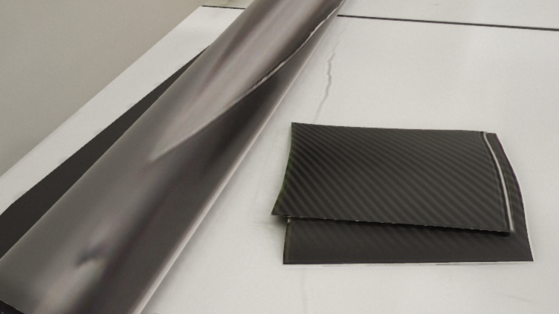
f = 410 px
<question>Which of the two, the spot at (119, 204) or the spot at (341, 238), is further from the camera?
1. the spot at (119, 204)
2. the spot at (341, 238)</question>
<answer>2. the spot at (341, 238)</answer>
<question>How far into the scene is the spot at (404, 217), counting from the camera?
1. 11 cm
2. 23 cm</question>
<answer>2. 23 cm</answer>
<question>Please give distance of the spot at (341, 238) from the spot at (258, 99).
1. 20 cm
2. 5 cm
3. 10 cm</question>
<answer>3. 10 cm</answer>
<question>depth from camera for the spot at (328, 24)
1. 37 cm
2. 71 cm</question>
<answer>1. 37 cm</answer>
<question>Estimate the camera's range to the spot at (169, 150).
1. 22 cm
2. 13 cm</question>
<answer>1. 22 cm</answer>
